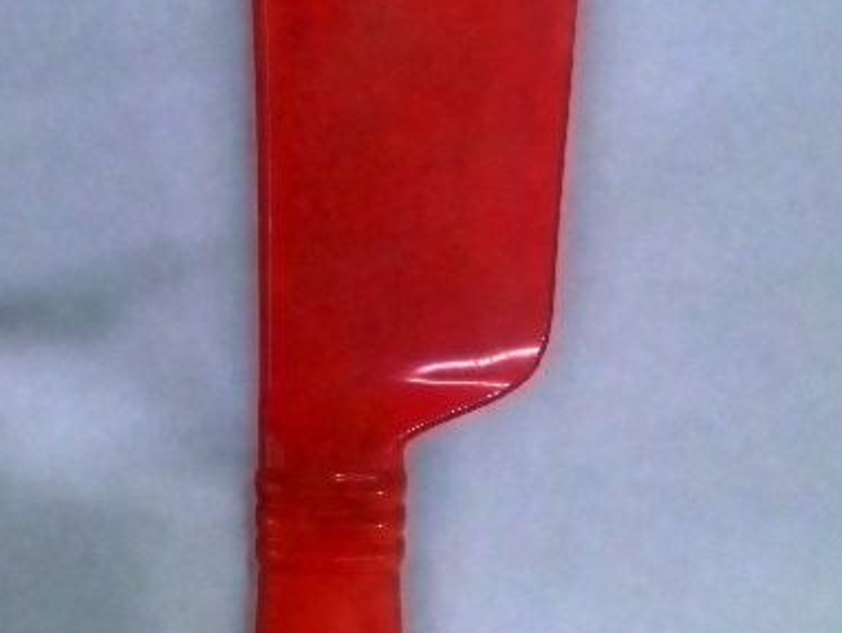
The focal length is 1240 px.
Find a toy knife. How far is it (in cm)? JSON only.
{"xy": [461, 126], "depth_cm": 15.5}
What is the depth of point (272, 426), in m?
0.173
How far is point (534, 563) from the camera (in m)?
0.188
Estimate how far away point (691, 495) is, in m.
0.183
